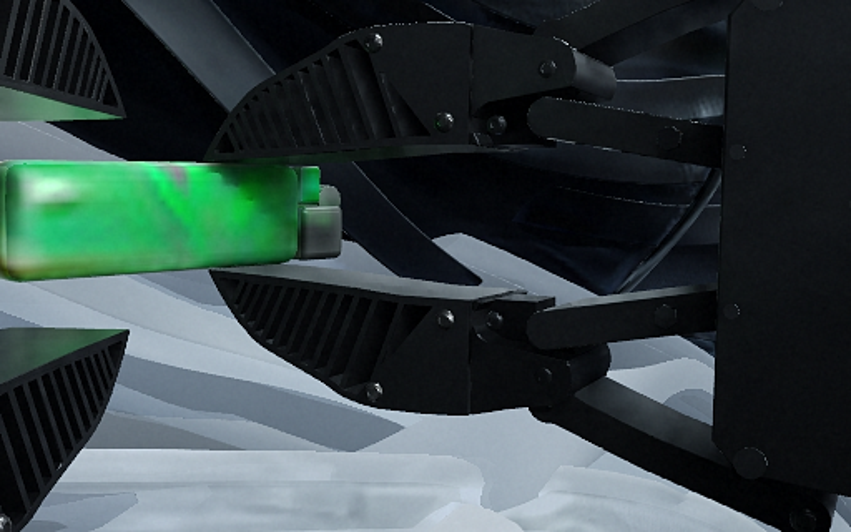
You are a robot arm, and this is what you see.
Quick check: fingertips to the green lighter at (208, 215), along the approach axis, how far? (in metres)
Around 0.033 metres
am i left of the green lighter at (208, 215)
Yes
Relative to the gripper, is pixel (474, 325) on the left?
No
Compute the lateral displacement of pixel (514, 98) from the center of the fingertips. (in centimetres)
Right 8.0 centimetres
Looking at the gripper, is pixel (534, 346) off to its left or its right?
Right
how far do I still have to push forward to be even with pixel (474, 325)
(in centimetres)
Around 2.1 centimetres
